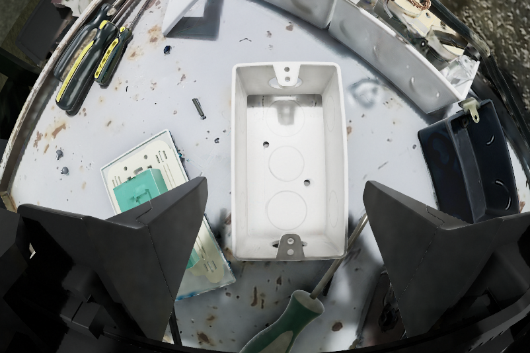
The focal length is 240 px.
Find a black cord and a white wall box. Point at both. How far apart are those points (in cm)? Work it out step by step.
Black cord: pixel (468, 36), depth ≈ 9.9 cm
White wall box: pixel (275, 178), depth ≈ 16.5 cm
Difference in the image plane ≈ 15.0 cm
Depth difference = 16.5 − 9.9 = 6.6 cm
Straight-line distance = √(difference in the image plane² + depth difference²) = √(15.0² + 6.6²) = 16.4 cm
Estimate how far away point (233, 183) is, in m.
0.122
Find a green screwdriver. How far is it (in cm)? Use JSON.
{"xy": [283, 335], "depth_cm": 13.6}
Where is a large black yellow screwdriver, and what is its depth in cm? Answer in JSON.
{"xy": [84, 65], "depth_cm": 16.6}
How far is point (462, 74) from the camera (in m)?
0.129
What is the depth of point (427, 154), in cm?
15.5
